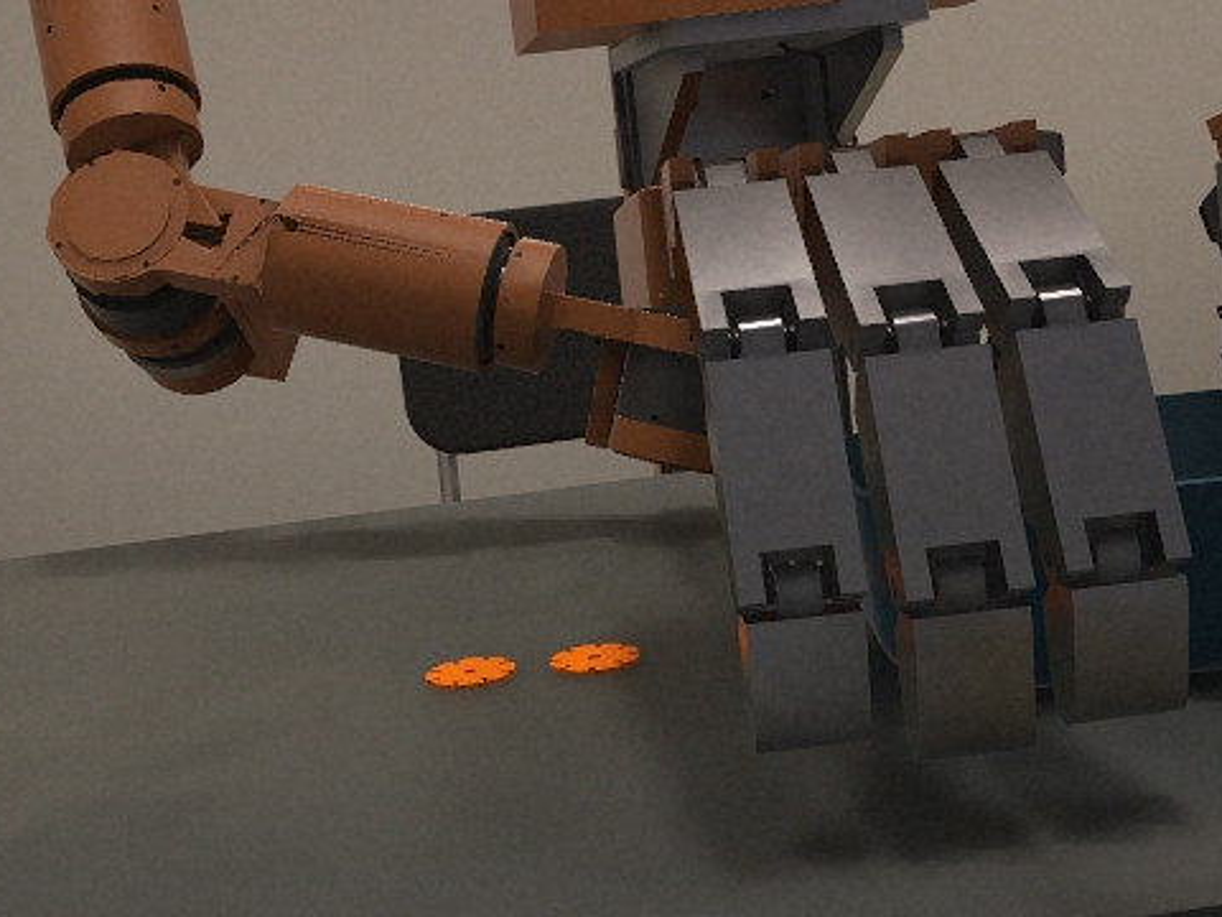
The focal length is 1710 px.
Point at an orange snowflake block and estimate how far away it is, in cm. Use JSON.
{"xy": [568, 663], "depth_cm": 60.3}
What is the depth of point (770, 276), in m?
0.439
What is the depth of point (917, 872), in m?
0.407
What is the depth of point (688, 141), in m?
1.175
